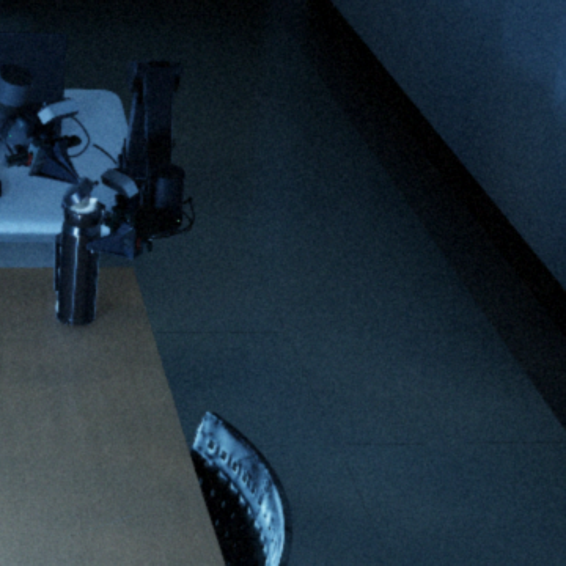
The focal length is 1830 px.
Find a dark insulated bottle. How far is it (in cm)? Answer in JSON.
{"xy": [76, 255], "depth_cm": 301.2}
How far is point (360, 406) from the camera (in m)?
4.444
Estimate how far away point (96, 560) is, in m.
2.422
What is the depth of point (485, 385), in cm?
456.7
